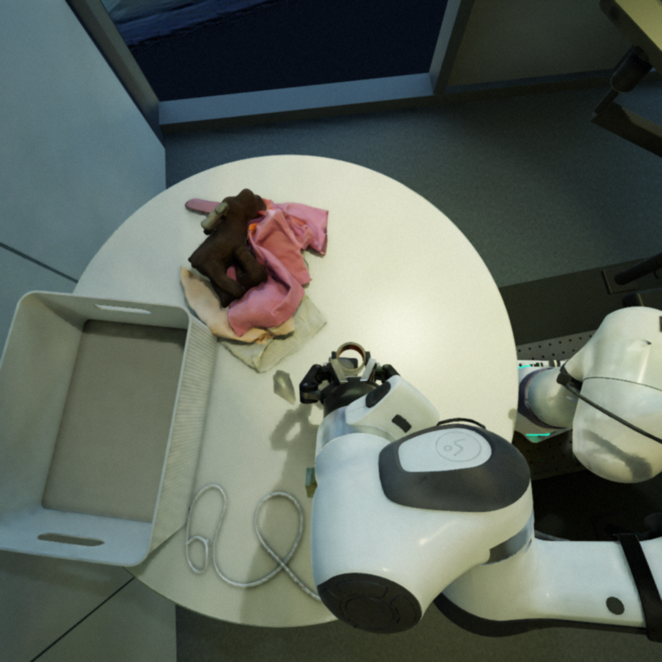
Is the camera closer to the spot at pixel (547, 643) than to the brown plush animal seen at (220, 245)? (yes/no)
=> No.
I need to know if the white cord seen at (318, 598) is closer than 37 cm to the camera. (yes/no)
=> No.
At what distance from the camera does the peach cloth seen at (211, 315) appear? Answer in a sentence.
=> The camera sees the peach cloth seen at (211, 315) at a depth of 73 cm.
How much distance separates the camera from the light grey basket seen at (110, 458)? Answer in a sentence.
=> In this image, the depth of the light grey basket seen at (110, 458) is roughly 72 cm.
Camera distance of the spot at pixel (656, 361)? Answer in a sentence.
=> In camera coordinates, the spot at pixel (656, 361) has a depth of 52 cm.
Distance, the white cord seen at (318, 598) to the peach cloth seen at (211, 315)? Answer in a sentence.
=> The white cord seen at (318, 598) and the peach cloth seen at (211, 315) are 54 cm apart.
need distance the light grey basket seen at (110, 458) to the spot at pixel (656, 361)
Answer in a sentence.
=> The distance of the light grey basket seen at (110, 458) from the spot at pixel (656, 361) is about 89 cm.
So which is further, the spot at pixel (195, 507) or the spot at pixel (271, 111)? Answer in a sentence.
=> Ranking the spot at pixel (195, 507) and the spot at pixel (271, 111) by depth, the farther comes out as the spot at pixel (271, 111).
